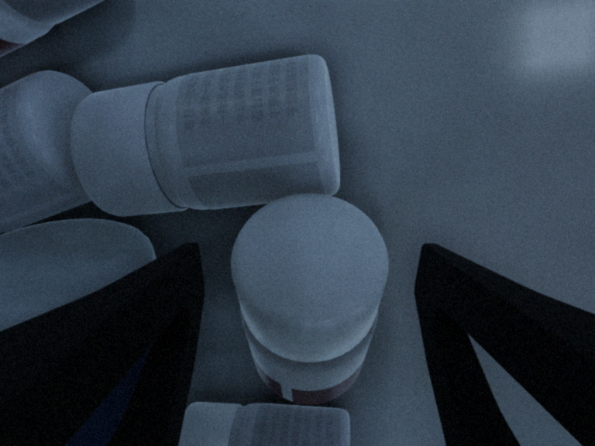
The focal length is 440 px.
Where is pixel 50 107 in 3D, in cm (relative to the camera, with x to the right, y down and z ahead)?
(-5.3, -2.5, 9.3)

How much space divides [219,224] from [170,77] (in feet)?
0.136

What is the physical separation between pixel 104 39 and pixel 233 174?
0.054 metres

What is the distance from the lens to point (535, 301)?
60mm

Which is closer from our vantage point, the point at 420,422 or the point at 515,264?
the point at 515,264

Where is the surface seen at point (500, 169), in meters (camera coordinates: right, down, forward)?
(0.052, -0.014, 0.111)

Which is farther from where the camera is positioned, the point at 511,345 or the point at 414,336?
the point at 414,336

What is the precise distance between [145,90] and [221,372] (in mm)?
98

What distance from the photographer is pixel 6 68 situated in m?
0.112

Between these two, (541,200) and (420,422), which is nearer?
(541,200)

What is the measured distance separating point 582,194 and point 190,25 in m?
0.106

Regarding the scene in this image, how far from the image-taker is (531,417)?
0.473ft

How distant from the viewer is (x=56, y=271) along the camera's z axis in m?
0.101

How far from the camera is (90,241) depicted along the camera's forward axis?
0.375ft

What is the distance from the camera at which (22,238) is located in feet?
0.376

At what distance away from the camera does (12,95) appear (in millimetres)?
89

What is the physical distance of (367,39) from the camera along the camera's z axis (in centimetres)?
10.1
